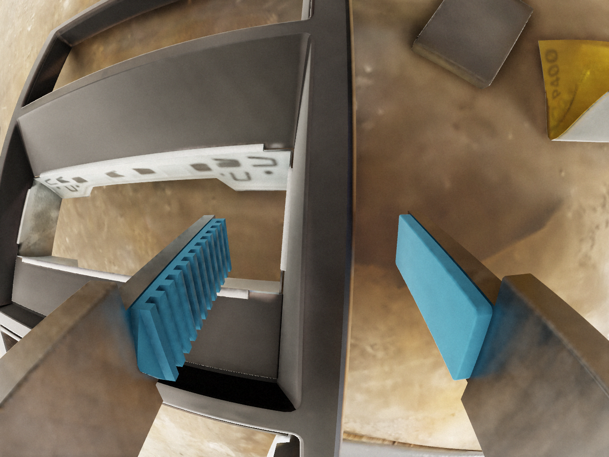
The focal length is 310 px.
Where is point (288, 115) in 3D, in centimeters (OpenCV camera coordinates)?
(-0.6, -4.2, 11.0)

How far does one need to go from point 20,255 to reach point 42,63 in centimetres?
13.9

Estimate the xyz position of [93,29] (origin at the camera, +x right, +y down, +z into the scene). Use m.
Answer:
(-0.150, -0.142, 0.151)

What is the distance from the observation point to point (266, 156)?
12.0cm

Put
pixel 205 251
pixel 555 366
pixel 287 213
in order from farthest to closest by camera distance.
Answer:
pixel 287 213 → pixel 205 251 → pixel 555 366

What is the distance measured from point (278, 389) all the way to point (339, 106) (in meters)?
0.093

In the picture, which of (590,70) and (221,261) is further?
(590,70)

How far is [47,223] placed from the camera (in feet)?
0.539

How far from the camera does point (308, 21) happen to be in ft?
0.316

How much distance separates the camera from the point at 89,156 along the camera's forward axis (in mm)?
135

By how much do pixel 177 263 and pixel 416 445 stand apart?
255mm

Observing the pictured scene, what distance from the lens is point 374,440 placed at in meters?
0.205

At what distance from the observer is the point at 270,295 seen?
103 mm

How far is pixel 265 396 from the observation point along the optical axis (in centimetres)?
9.0

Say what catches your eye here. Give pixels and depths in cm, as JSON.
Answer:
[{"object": "dark grey block", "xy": [480, 56], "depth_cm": 12.0}]

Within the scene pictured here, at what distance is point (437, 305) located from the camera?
0.183 feet

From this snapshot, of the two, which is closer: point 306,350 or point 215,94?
point 306,350

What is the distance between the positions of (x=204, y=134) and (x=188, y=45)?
0.130 feet
